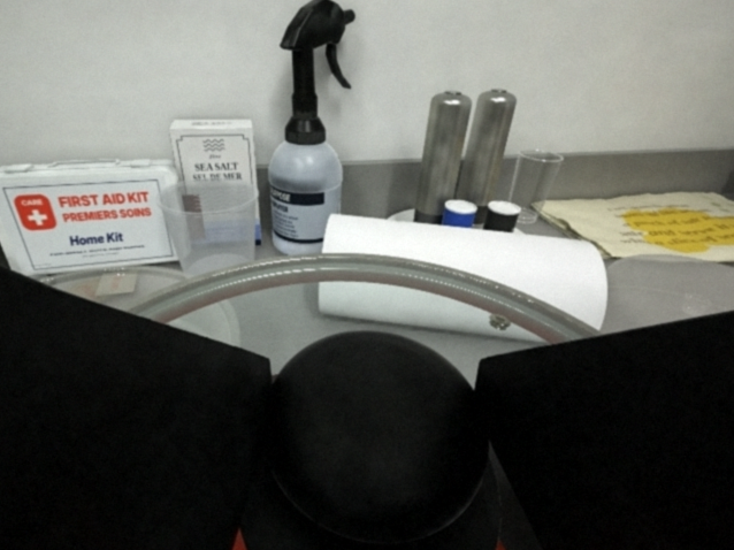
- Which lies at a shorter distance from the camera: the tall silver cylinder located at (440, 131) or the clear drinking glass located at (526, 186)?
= tall silver cylinder
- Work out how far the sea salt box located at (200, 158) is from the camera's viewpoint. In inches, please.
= 18
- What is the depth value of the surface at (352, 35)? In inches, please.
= 20
